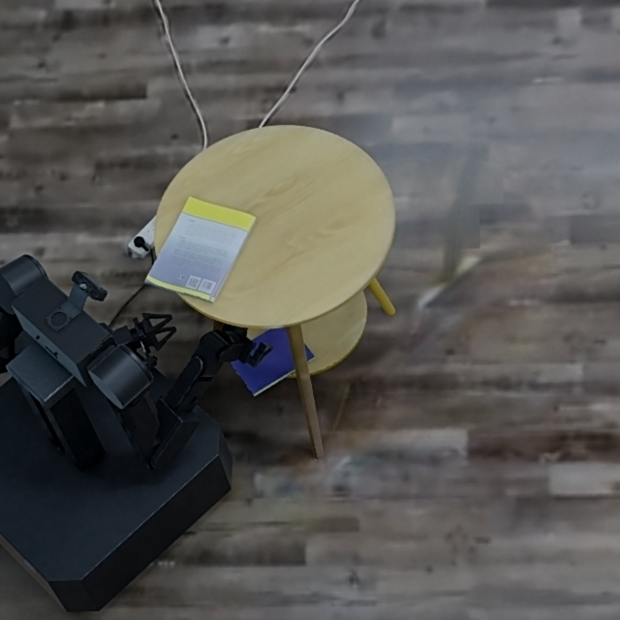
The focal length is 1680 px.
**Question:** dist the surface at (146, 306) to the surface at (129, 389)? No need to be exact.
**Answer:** 1.0 m

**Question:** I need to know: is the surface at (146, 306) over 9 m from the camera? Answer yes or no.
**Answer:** no

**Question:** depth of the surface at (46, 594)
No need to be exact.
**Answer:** 4.5 m

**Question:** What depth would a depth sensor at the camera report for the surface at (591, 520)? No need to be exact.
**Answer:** 4.4 m

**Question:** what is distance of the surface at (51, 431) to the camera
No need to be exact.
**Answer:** 4.4 m

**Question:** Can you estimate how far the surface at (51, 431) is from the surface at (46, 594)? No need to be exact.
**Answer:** 0.5 m

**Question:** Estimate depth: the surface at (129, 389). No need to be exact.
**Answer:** 4.0 m

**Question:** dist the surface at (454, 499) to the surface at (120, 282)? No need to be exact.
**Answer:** 1.2 m

